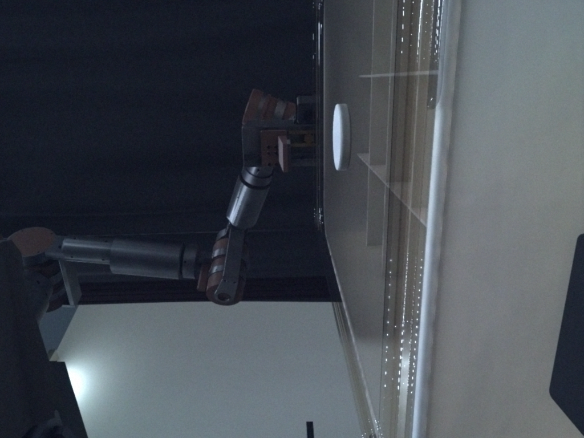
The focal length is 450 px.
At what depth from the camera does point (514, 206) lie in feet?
0.327

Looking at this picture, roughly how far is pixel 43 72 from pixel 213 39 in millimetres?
591

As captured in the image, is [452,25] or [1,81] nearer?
[452,25]

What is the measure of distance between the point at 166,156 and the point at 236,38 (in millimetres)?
506

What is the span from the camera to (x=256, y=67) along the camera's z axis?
152.5cm

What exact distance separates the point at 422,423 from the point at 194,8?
1543mm

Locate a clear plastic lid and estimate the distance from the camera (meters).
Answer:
(361, 54), 0.185 meters

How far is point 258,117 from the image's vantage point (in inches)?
26.24

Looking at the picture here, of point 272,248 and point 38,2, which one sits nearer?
point 38,2

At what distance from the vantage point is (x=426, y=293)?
0.339ft

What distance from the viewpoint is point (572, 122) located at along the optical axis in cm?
9.5

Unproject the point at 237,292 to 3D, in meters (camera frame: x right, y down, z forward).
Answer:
(-0.097, 0.131, 0.797)

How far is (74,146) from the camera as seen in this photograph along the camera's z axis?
162.6 cm

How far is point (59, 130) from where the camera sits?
1.620 meters

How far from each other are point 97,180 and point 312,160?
1.492 meters

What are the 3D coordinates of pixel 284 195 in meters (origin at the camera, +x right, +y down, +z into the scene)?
(-0.028, -0.092, 1.784)

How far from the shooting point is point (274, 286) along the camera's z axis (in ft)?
5.484

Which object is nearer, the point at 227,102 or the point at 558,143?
the point at 558,143
